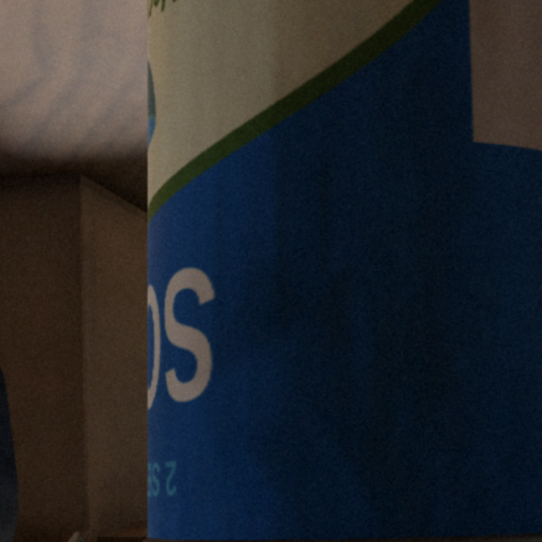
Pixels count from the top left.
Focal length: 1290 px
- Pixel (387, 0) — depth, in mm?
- 151 millimeters
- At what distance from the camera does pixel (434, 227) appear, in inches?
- 5.8 inches
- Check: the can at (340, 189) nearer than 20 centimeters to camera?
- yes
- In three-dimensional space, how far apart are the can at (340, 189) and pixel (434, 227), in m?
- 0.012 meters
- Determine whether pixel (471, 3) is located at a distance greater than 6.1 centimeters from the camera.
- yes
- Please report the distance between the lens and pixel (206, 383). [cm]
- 15.4 centimeters
